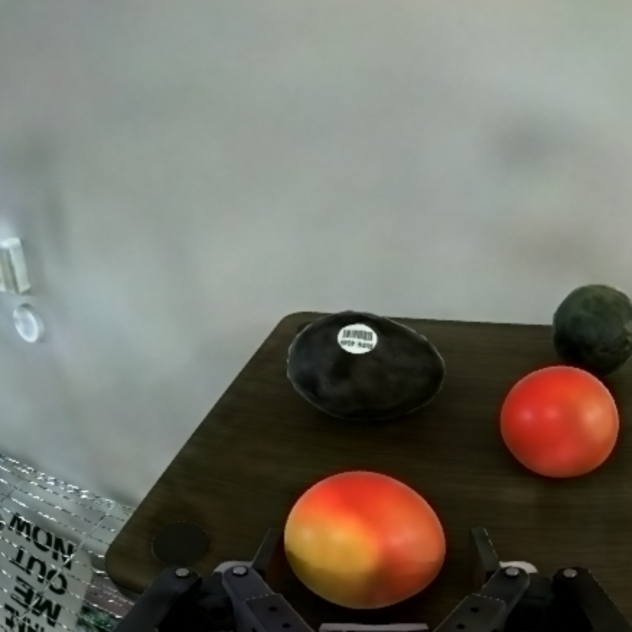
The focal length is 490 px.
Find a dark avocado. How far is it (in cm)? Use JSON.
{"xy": [383, 377], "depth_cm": 26.4}
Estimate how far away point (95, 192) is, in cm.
57.4
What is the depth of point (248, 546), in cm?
19.9
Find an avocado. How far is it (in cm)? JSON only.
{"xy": [600, 341], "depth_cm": 29.0}
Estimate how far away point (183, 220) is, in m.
0.56
